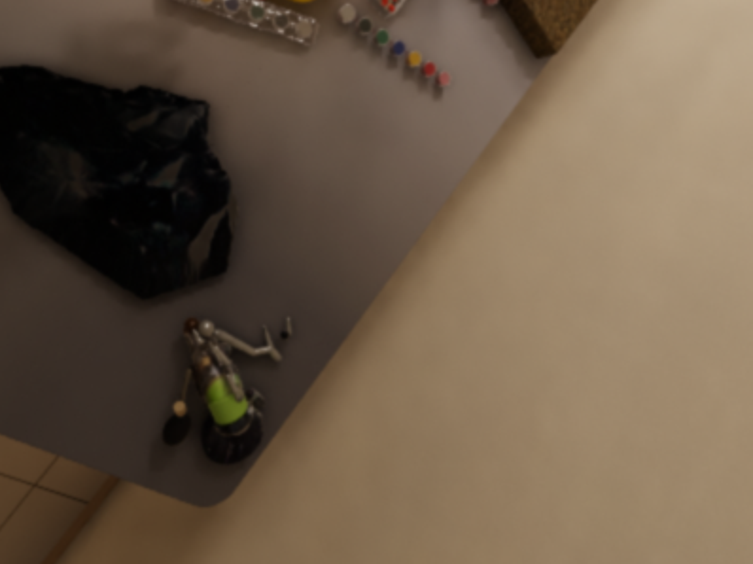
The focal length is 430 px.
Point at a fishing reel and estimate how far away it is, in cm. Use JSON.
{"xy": [226, 432], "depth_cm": 61.4}
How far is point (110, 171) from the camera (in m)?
0.54
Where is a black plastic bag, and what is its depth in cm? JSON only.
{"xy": [140, 144], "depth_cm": 54.5}
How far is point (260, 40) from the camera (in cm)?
60.5
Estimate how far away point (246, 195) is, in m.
0.63
